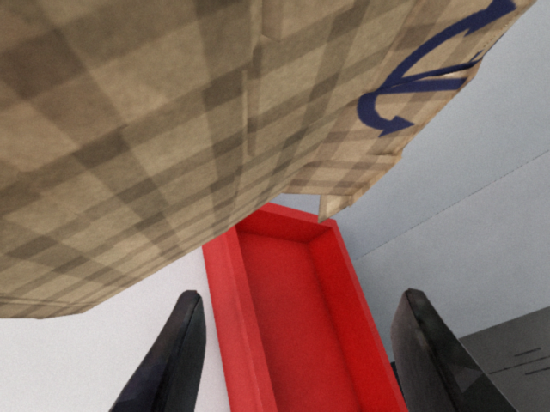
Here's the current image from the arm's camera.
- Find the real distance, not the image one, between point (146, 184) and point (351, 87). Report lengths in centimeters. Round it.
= 10
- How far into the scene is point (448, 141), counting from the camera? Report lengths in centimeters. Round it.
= 75
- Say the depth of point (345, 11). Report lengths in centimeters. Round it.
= 12
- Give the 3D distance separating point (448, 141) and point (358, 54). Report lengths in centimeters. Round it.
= 67
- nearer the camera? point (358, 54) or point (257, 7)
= point (257, 7)
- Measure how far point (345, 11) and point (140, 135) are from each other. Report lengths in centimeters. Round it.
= 7
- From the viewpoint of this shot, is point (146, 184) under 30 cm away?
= Yep.
